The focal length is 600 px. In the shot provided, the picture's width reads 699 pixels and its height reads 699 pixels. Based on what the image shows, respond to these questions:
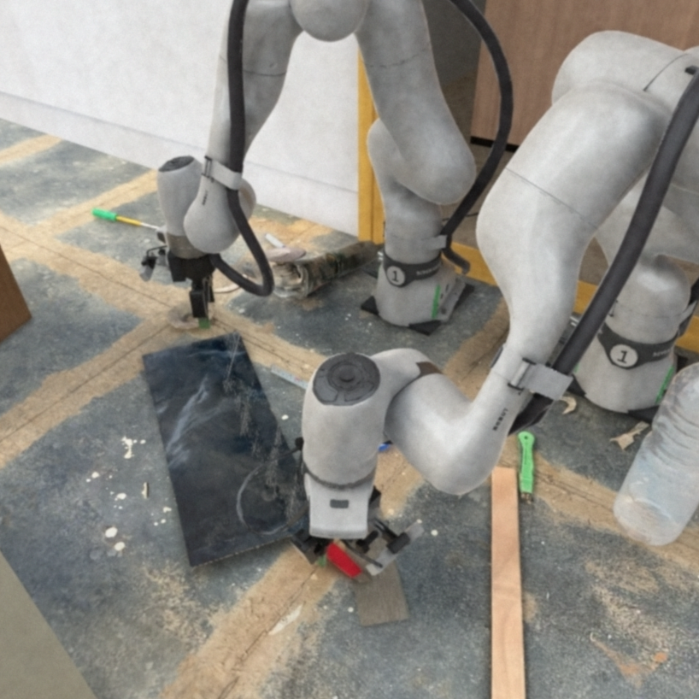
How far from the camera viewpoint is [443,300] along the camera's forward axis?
1302mm

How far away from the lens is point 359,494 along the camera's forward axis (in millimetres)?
674

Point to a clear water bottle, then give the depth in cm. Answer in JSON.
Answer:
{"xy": [690, 444], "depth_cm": 73.3}

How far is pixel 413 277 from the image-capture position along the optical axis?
120.2 centimetres

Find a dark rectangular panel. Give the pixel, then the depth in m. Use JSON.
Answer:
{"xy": [199, 401], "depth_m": 1.102}

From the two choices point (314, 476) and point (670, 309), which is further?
point (670, 309)

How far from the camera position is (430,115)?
3.240ft

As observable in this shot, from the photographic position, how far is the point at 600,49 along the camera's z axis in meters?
0.624

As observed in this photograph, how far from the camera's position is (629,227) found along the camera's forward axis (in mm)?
562

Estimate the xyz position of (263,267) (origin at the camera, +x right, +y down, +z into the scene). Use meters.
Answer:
(-0.150, -0.143, 1.040)

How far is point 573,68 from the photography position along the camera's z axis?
0.638 metres

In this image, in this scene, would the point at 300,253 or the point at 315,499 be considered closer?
the point at 315,499

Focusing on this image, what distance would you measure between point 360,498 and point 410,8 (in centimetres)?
70.4

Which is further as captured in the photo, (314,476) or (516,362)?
(314,476)

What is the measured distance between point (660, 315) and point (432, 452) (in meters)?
0.548

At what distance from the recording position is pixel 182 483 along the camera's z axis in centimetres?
95.0

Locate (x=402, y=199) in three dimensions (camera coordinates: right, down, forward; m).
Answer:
(0.099, -0.283, 1.149)

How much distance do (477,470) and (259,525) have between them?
0.393 meters

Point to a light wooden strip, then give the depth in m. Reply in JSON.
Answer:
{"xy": [508, 696], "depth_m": 0.706}

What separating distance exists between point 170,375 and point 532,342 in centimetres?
77.3
